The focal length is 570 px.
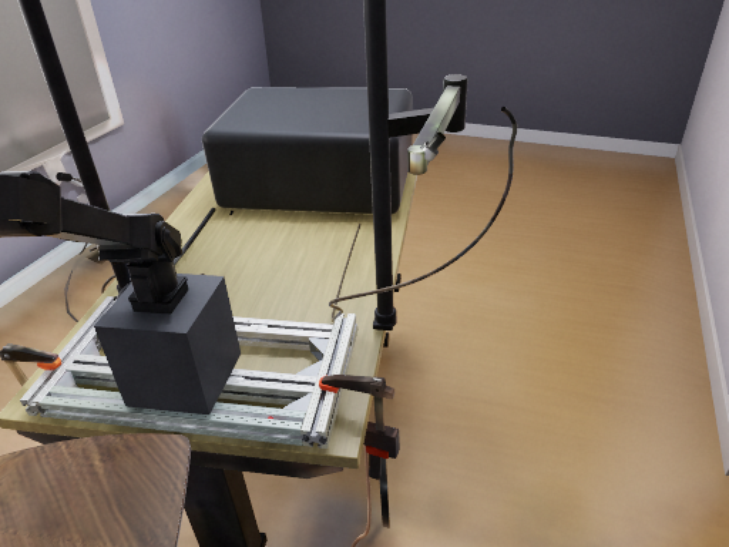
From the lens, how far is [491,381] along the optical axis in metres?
2.00

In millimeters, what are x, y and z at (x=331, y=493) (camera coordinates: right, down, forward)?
(-97, 637, 1654)

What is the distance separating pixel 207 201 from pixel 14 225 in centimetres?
106.4

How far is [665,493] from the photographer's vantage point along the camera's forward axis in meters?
1.62

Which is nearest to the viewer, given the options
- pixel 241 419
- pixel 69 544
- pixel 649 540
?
pixel 69 544

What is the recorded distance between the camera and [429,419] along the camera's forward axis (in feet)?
6.13

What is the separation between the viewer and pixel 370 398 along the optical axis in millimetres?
948

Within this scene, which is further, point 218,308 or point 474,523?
point 474,523

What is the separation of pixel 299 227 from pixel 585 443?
112.5 centimetres

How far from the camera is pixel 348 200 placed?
139.1 cm

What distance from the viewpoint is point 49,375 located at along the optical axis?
3.168ft

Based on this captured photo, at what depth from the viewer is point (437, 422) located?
1.86m

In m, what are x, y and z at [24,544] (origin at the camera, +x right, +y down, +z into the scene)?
(-0.315, 0.251, 0.529)

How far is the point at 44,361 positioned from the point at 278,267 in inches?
19.11

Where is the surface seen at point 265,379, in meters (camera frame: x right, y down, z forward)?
(-0.163, 0.175, 0.942)

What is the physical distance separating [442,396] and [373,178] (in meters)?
1.22

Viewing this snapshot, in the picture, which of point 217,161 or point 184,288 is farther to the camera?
point 217,161

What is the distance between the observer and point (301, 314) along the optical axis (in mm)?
1124

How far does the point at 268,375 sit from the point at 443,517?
90.3 centimetres

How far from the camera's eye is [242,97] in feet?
5.09

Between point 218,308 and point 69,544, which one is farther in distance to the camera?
point 218,308

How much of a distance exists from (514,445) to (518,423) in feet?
0.29

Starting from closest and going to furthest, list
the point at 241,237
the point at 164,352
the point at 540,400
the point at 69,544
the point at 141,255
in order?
the point at 69,544 < the point at 141,255 < the point at 164,352 < the point at 241,237 < the point at 540,400
